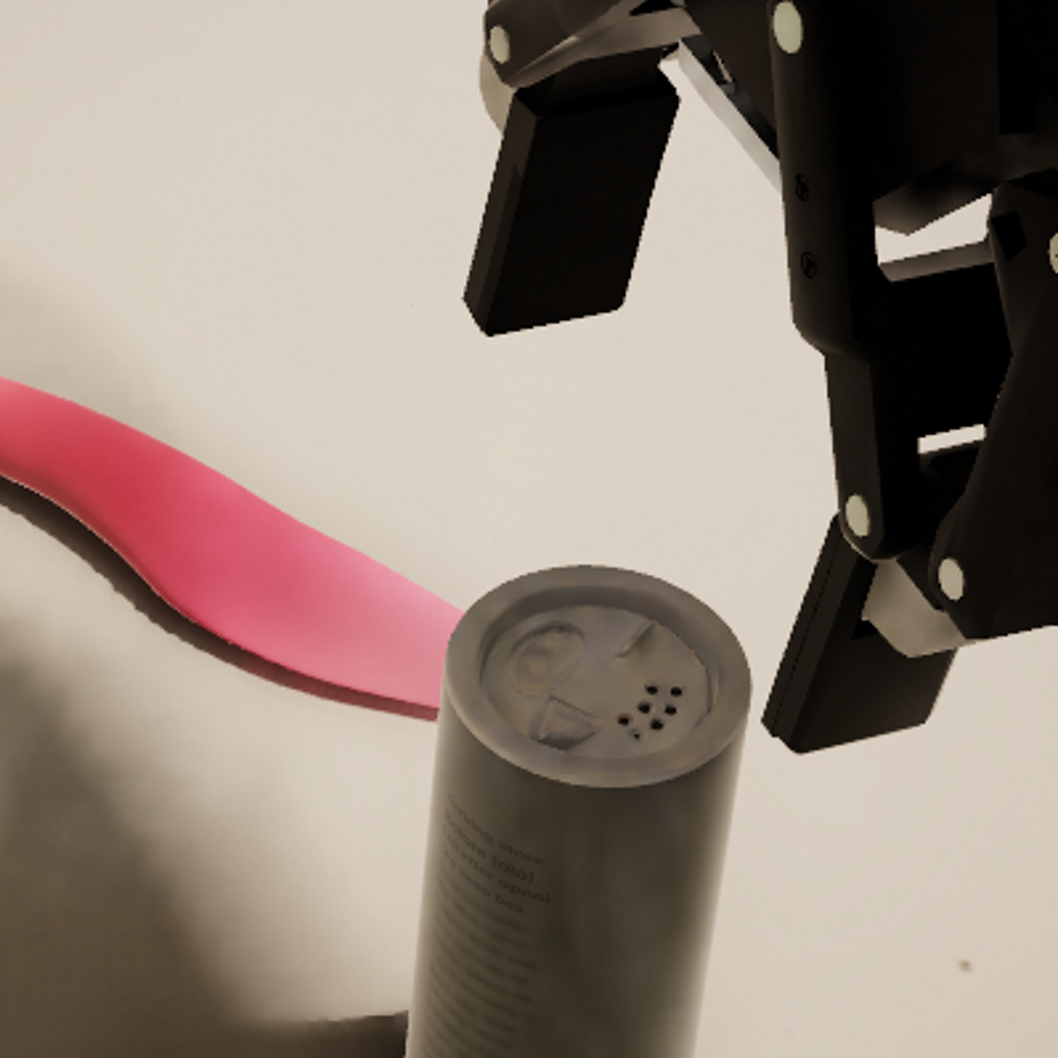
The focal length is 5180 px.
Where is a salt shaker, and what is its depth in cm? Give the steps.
Position in the image: (552, 709)
Edge pixels: (424, 869), (718, 899)
Apparent span = √((718 − 424)² + (899 − 869)²) = 296 px
True span ≈ 4.0 cm
Distance = focal length × true span / apparent span = 5180 × 4.0 / 296 = 70.0 cm
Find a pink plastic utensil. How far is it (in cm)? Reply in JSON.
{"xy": [242, 574], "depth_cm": 80.9}
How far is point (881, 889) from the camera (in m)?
0.78
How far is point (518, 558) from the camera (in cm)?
82.4
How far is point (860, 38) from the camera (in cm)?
58.4
